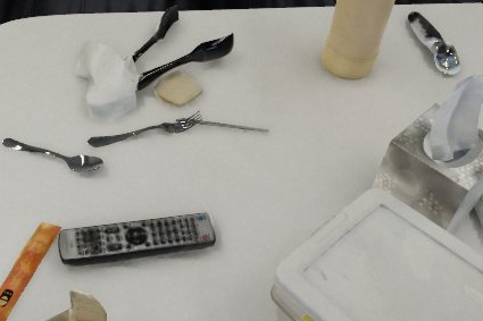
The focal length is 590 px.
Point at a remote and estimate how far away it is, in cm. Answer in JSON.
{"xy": [196, 236], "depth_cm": 78.2}
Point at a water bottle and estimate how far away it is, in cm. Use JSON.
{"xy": [354, 9], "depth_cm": 93.7}
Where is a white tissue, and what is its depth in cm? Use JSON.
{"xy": [107, 92], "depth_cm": 94.3}
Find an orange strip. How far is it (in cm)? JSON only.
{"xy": [34, 251], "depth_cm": 77.8}
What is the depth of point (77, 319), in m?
0.596
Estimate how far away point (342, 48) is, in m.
0.996
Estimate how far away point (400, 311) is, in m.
0.608
